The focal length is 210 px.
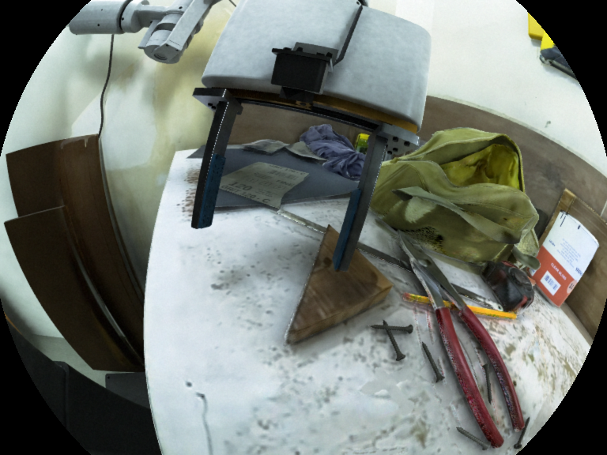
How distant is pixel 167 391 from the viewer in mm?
85

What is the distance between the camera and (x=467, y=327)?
14.8 cm

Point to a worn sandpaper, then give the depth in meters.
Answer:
[258,144], 0.484 meters

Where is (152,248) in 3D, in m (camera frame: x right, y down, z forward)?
(-0.156, 0.022, 0.183)

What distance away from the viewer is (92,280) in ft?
1.57

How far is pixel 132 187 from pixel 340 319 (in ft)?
2.17

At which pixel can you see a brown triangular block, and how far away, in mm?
(314, 311), 138 mm

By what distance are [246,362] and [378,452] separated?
103 mm

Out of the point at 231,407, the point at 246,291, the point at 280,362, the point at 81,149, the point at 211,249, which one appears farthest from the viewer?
the point at 81,149

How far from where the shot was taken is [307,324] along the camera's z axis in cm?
12.9

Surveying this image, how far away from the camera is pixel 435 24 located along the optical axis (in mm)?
375

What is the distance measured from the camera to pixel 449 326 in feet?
0.44

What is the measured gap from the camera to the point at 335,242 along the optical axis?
8.05 inches

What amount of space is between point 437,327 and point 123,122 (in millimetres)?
740

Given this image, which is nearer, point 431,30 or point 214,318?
point 214,318

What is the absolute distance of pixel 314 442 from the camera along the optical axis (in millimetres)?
77

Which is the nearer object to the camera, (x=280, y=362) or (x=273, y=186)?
(x=280, y=362)

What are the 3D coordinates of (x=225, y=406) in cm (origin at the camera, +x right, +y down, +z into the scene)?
(-4.5, 10.4, 8.8)

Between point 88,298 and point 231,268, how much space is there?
0.80m

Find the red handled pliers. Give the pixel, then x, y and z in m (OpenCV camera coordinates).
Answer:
(456, 354), at (0.116, 0.096, 0.114)
